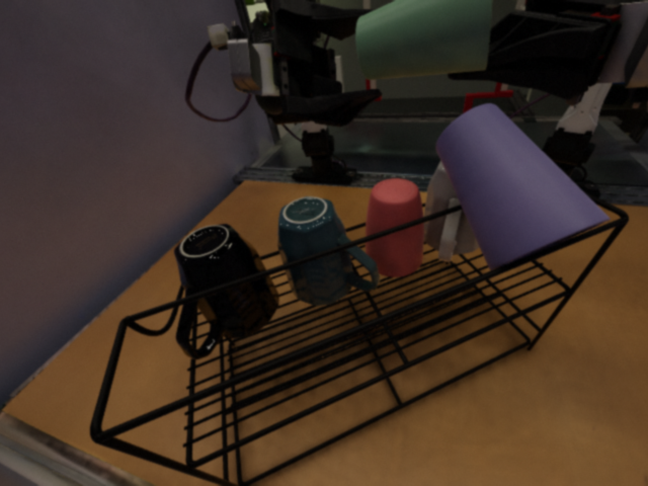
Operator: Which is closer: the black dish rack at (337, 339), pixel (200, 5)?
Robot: The black dish rack at (337, 339).
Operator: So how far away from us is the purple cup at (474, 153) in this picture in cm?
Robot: Roughly 21.5cm.
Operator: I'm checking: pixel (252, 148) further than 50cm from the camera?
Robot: Yep.
